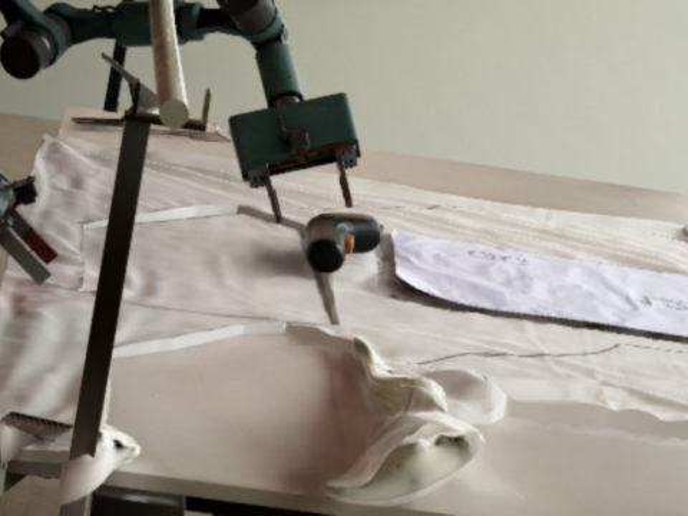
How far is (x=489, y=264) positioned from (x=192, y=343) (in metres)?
0.655

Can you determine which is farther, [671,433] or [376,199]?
[376,199]

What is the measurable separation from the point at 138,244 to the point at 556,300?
520 mm

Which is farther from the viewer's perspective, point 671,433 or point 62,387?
point 671,433

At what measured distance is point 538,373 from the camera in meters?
3.312

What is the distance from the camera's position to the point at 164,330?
10.659 ft

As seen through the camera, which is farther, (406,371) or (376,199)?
(376,199)

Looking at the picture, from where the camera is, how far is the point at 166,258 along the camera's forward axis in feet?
11.814

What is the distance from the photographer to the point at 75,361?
120.96 inches

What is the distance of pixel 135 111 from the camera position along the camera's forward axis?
2637mm

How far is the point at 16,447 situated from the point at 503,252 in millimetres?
1277

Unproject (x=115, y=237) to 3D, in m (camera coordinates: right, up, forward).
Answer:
(-0.205, 0.019, 2.662)

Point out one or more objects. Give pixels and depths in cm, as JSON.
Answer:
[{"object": "black electric scissors", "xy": [330, 245], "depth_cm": 360.6}, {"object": "rusty white bar", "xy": [169, 78], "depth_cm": 271.1}]

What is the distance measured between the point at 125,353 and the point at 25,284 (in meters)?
0.247

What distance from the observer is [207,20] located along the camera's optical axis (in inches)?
150.71

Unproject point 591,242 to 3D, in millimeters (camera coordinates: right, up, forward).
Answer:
(340, 21, 4074)

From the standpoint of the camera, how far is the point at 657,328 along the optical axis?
3.581m

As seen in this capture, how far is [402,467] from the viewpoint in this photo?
276.3 centimetres
